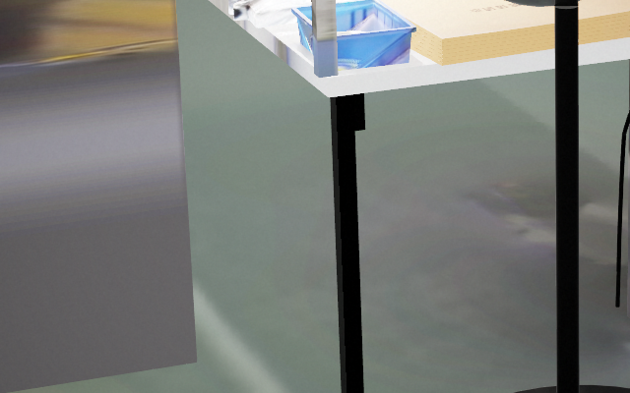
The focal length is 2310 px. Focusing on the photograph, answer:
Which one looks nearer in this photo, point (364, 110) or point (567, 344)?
point (567, 344)

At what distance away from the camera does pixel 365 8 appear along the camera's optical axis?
4478 millimetres

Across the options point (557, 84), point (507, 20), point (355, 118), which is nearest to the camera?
point (557, 84)

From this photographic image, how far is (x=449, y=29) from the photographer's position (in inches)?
169.55

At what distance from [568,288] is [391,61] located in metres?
0.533

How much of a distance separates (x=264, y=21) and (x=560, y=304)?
83.3 centimetres

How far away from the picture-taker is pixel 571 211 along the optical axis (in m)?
4.152

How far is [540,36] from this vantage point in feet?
14.198

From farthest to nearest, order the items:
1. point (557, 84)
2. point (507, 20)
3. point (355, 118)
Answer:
point (355, 118) > point (507, 20) > point (557, 84)

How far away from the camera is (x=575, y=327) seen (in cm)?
422.8

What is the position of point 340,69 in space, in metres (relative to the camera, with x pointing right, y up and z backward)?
(0.046, 0.235, -4.260)

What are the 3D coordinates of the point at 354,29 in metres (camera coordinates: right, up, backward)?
(0.077, 0.324, -4.481)

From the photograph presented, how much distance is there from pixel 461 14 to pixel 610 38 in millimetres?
288

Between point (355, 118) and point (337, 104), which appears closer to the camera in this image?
point (337, 104)

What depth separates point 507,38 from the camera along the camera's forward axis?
14.109 feet

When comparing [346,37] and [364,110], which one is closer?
[346,37]

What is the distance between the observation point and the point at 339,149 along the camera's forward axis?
428.1 centimetres

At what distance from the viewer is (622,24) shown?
4388 mm

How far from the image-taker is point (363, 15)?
4.480m

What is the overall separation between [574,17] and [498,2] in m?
0.469

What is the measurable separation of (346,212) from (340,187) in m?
0.054

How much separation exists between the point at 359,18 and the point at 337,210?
0.403m

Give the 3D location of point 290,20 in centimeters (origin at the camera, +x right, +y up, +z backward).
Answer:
(-4.8, 34.9, -455.4)
